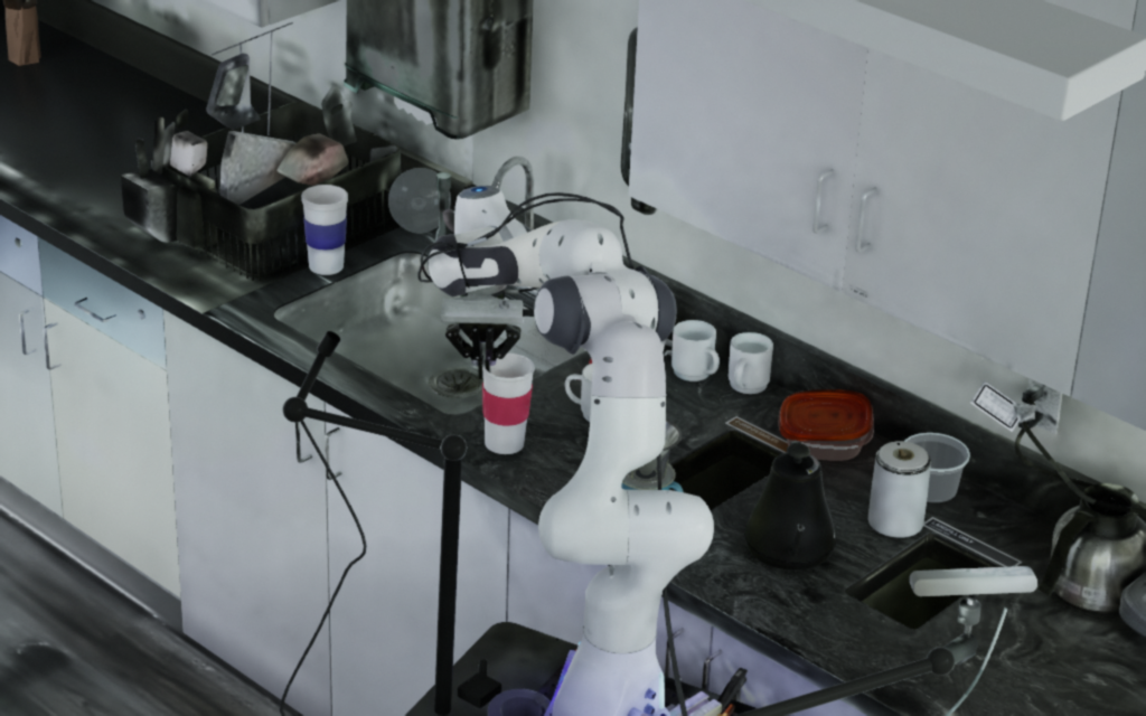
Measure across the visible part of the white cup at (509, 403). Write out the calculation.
Real size ≈ 8.2 cm
Edge pixels: (482, 403), (530, 403)
Apparent size = 530 - 482 = 48 px
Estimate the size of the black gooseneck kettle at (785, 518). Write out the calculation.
Real size ≈ 13.4 cm
Edge pixels: (750, 514), (832, 524)
Apparent size = √((832 - 750)² + (524 - 514)²) = 83 px
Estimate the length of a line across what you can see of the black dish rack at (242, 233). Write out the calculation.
Real size ≈ 43.6 cm
Edge pixels: (180, 242), (346, 100)
Apparent size = √((346 - 180)² + (242 - 100)²) = 218 px
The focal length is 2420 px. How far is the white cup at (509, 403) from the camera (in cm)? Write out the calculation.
Depth = focal length · real size / apparent size = 2420 · 8.2 / 48 = 413.4 cm
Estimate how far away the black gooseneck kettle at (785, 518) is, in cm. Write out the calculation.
Depth = focal length · real size / apparent size = 2420 · 13.4 / 83 = 390.7 cm
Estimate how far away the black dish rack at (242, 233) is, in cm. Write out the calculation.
Depth = focal length · real size / apparent size = 2420 · 43.6 / 218 = 484.0 cm
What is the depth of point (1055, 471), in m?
4.07
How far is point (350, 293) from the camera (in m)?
4.78
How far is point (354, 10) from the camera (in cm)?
463.7
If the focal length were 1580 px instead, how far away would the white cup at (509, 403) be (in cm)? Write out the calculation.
Depth = focal length · real size / apparent size = 1580 · 8.2 / 48 = 269.9 cm
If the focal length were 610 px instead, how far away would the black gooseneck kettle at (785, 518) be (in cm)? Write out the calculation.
Depth = focal length · real size / apparent size = 610 · 13.4 / 83 = 98.5 cm
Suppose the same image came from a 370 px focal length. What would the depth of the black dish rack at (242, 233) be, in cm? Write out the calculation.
Depth = focal length · real size / apparent size = 370 · 43.6 / 218 = 74.0 cm
